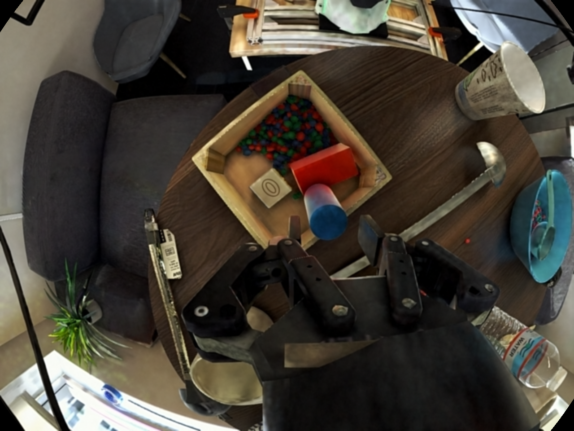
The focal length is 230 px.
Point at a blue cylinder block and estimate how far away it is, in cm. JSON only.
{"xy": [323, 205], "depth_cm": 16.8}
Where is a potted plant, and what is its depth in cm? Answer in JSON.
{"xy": [90, 313], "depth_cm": 70.3}
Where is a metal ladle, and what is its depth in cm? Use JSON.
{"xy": [494, 164], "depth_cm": 19.9}
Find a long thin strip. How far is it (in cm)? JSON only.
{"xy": [165, 259], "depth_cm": 26.6}
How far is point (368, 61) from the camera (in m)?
0.241
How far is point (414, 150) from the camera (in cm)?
25.2
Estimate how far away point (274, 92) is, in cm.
19.1
